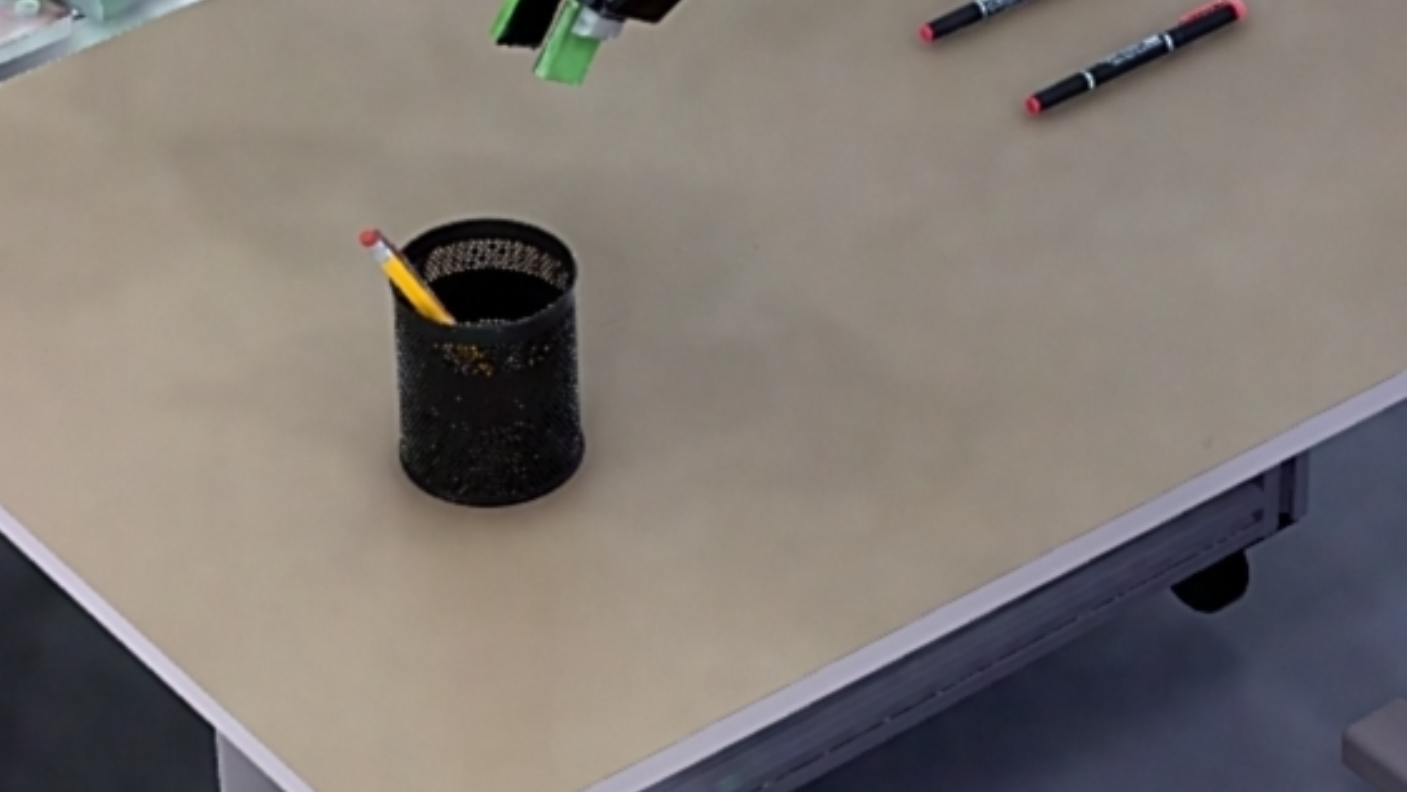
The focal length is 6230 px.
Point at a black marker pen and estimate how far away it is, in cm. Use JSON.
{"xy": [998, 1], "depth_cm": 305.2}
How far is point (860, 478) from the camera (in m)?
2.755
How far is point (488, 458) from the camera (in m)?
2.731
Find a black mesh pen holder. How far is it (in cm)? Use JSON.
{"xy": [516, 466], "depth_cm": 273.6}
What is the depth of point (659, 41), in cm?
304.7
